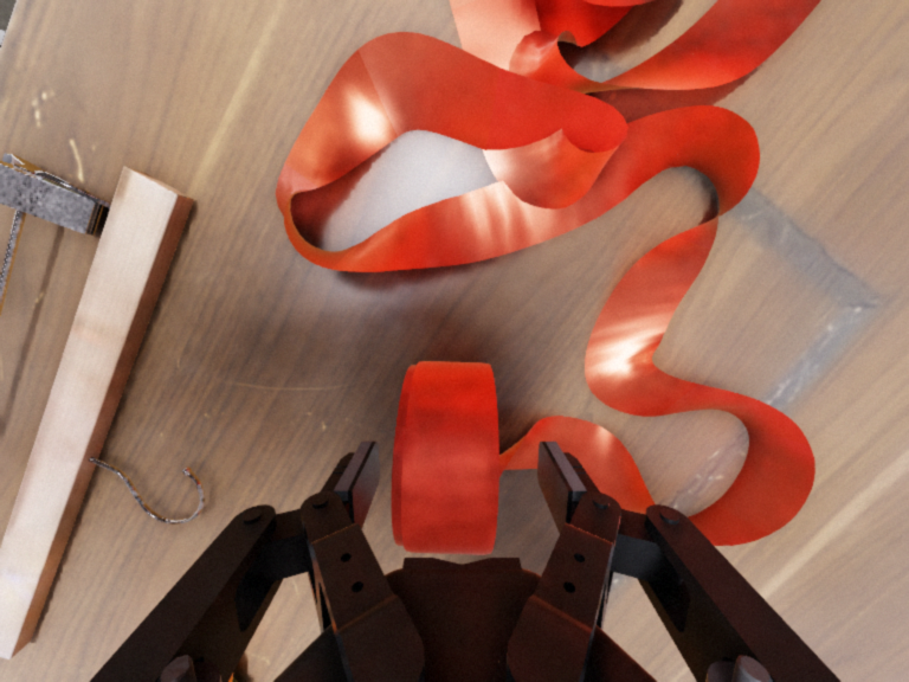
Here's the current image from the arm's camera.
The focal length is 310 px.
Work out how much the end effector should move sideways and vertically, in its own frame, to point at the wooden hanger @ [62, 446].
Left by 238 millimeters, down by 16 millimeters.
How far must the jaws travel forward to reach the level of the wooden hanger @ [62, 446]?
35 millimeters.
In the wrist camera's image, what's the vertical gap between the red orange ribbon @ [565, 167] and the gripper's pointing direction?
Up by 135 millimeters.
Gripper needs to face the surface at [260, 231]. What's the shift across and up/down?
Left by 111 millimeters, up by 109 millimeters.
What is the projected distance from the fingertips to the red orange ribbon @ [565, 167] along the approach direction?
27 millimeters.
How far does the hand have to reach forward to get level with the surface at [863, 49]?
47 millimeters.
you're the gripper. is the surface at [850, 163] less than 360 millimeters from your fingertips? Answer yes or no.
Yes.
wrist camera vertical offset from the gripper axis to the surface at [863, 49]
Up by 196 millimeters.
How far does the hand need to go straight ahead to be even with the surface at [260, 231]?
48 millimeters.
